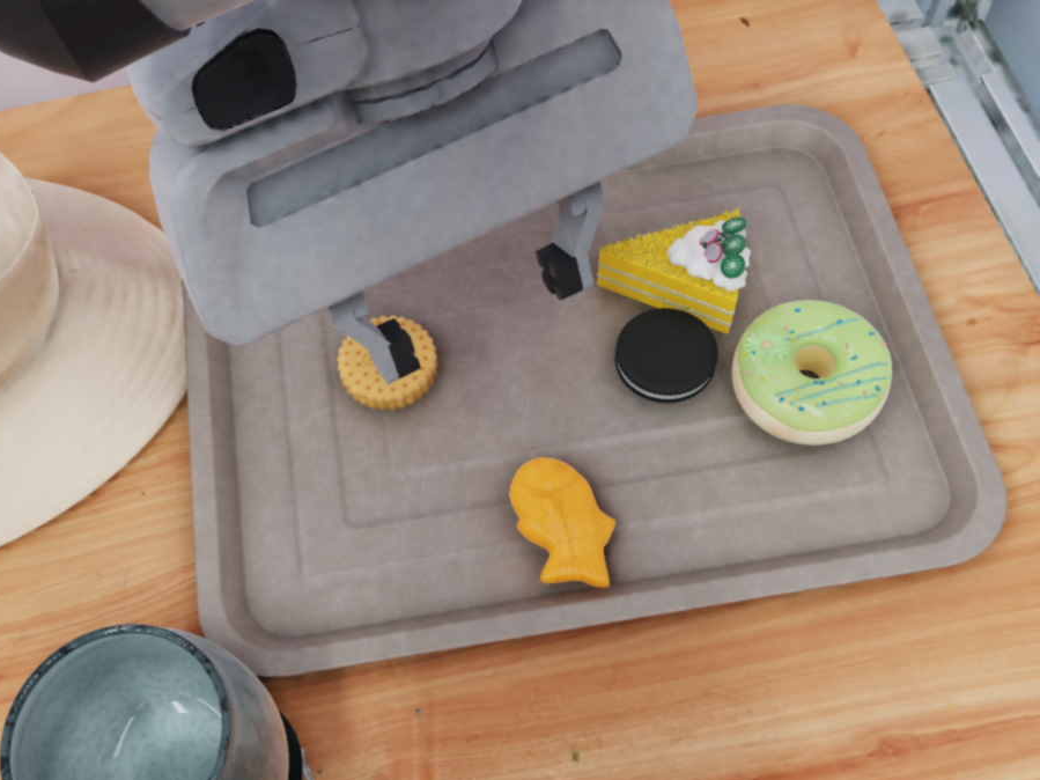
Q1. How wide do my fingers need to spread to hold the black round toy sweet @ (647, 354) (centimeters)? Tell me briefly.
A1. Maybe 4.8 cm.

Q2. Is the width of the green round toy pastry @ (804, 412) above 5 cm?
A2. yes

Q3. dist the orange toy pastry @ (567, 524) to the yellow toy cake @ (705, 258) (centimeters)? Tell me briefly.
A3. That's roughly 14.1 cm.

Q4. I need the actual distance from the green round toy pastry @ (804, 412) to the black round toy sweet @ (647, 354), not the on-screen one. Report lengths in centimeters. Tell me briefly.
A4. The distance is about 7.7 cm.

